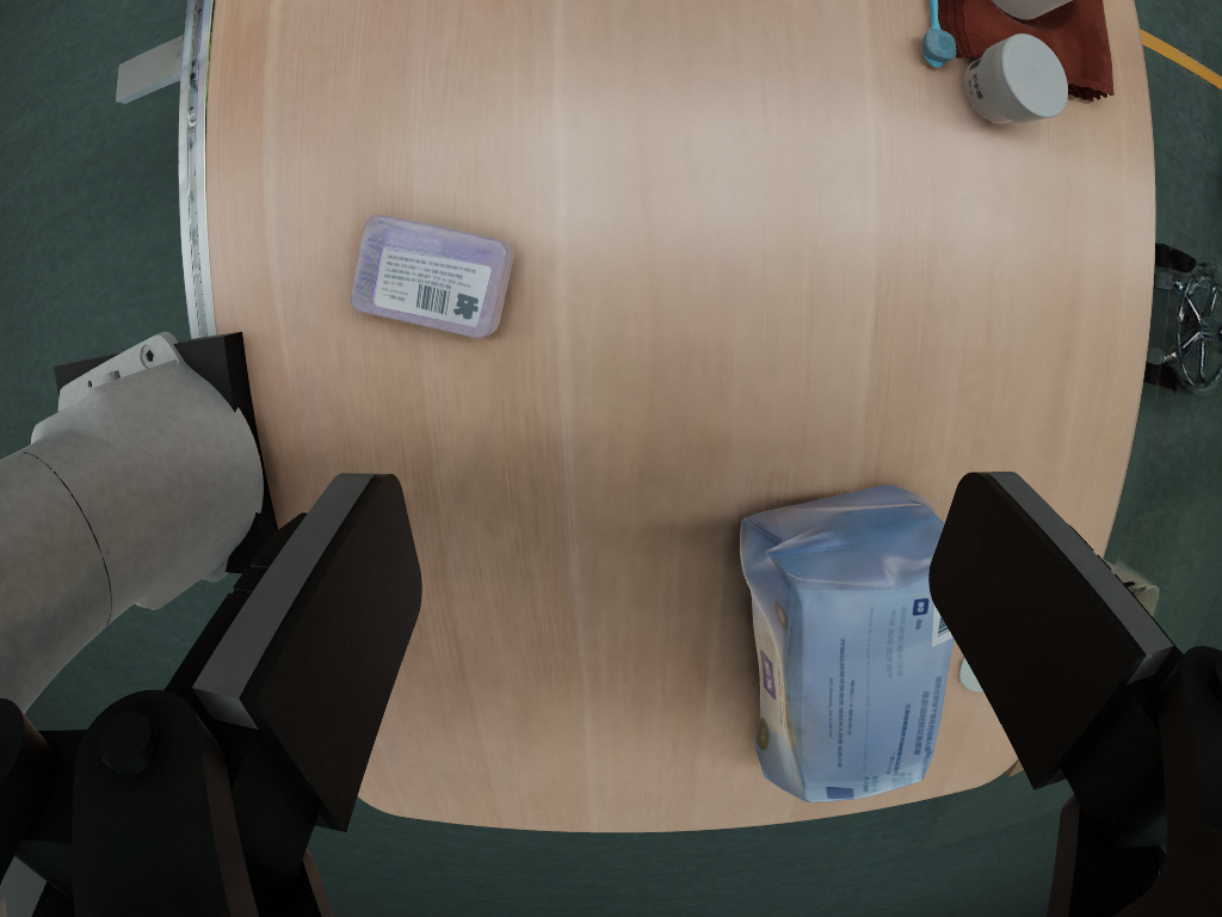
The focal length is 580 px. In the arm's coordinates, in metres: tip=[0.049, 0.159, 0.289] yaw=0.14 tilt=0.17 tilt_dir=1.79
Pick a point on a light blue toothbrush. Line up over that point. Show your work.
Light blue toothbrush: pixel (939, 49)
Where the gripper would land: (635, 323)
Gap right in the picture ≈ 0.183 m
Gap up in the picture ≈ 0.183 m
Picture right, in the arm's axes = (cos(yaw), sin(yaw)) = (cos(0.14), sin(0.14)) = (0.990, 0.140)
Picture up, in the arm's axes = (-sin(yaw), cos(yaw)) = (-0.140, 0.990)
Move = gap right × picture right + gap up × picture up = 0.183 × (0.990, 0.140) + 0.183 × (-0.140, 0.990) = (0.156, 0.207) m
Target = tip + move = (0.049, 0.159) + (0.156, 0.207) = (0.205, 0.366) m
Distance to move = √(0.156² + 0.207²) = 0.259 m
Already lined up (within 0.02 m)? 0.259 ≥ 0.02, so no
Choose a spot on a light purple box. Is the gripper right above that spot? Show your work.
Light purple box: pixel (394, 258)
Where the gripper would land: (635, 323)
Gap right in the picture ≈ -0.132 m
Gap up in the picture ≈ 0.042 m
Picture right, in the arm's axes = (cos(yaw), sin(yaw)) = (cos(0.14), sin(0.14)) = (0.990, 0.140)
Picture up, in the arm's axes = (-sin(yaw), cos(yaw)) = (-0.140, 0.990)
Move = gap right × picture right + gap up × picture up = -0.132 × (0.990, 0.140) + 0.042 × (-0.140, 0.990) = (-0.137, 0.023) m
Target = tip + move = (0.049, 0.159) + (-0.137, 0.023) = (-0.088, 0.182) m
Distance to move = √((-0.137)² + 0.023²) = 0.139 m
Lined up (within 0.02 m)? 0.139 ≥ 0.02, so no
